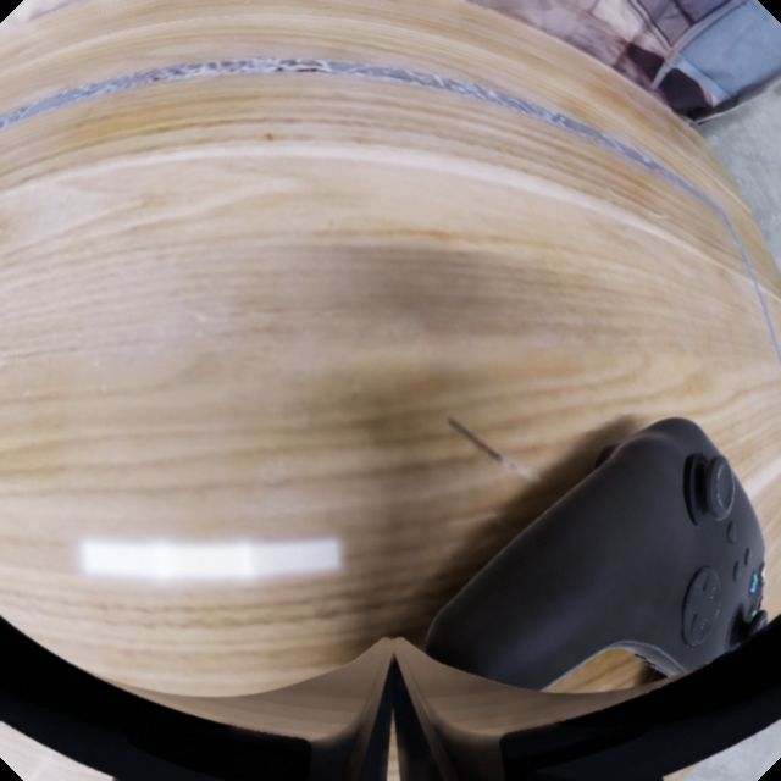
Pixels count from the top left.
The spot at (349, 14): offset from the fingertips, in the hand frame? Give it in inches.
Left 1.2 inches, then up 12.7 inches, then forward 6.0 inches.
How much does the wrist need to advance for the fingertips to be even with the spot at (741, 325)? Give it in inches.
5.2 inches.
How far should you strafe to line up with the spot at (741, 325)? Give it in inches.
Right 10.8 inches.
How far should I advance the hand so its fingertips are level with the spot at (405, 306)? Give it in inches.
1.9 inches.
